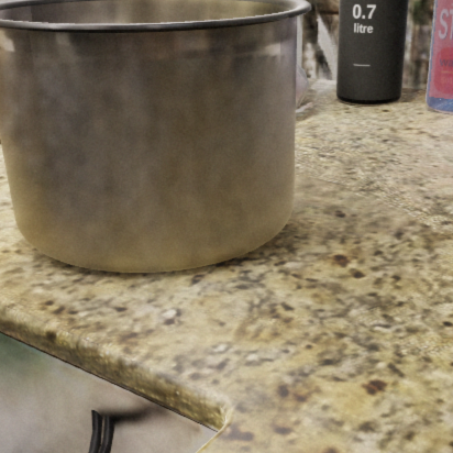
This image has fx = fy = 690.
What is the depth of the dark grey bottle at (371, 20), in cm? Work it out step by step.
True size ≈ 7.3 cm
Endpoints: (338, 19), (406, 22)
Apparent size = sqrt((406 - 338)^2 + (22 - 19)^2) = 68 px
Distance from the camera = focal length * true size / apparent size = 690 * 7.3 / 68 = 74.1 cm
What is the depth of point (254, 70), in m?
0.36
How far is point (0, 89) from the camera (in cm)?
36.7
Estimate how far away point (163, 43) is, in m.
0.33
